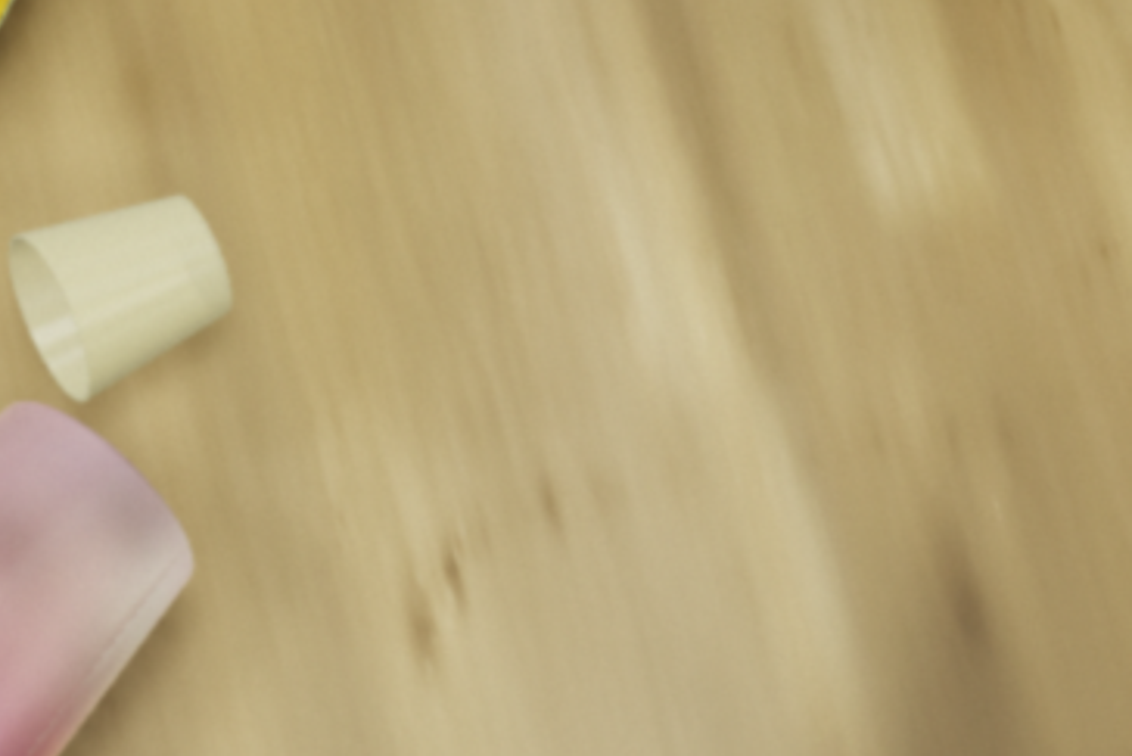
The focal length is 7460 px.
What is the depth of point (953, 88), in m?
1.766
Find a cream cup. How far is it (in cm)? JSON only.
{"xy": [113, 266], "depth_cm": 171.5}
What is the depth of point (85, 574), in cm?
166.8
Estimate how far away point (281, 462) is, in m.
1.737
